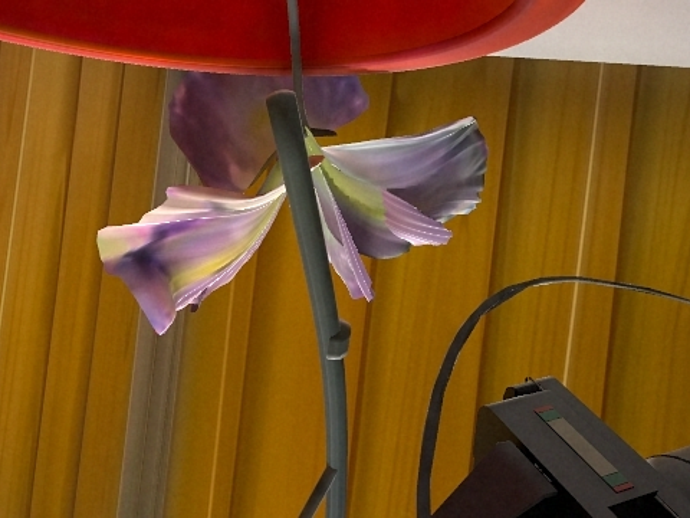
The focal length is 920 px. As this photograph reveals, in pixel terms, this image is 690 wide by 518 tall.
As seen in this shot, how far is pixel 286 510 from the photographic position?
0.918m

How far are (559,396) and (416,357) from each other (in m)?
0.660

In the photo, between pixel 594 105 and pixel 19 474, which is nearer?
pixel 19 474

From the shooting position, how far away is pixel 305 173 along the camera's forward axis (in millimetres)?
115

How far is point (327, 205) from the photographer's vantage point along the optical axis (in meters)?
0.293

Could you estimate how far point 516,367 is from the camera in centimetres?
88.1

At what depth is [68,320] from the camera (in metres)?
0.774

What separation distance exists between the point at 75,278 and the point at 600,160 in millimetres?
493

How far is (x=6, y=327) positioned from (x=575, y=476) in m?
0.557

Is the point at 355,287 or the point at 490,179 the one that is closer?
the point at 355,287

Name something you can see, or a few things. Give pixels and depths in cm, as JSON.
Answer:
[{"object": "purple iris", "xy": [181, 261], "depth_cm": 27.6}]

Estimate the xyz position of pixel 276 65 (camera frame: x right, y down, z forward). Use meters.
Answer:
(-0.020, -0.056, 0.269)

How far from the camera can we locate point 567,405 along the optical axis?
0.237 metres

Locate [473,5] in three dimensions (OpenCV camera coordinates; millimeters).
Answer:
(31, -60, 219)

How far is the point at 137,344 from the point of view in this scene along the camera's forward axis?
0.923 metres

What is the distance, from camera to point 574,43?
0.765 metres

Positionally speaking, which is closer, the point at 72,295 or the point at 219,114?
the point at 219,114

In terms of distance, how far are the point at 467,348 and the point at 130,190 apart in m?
0.355
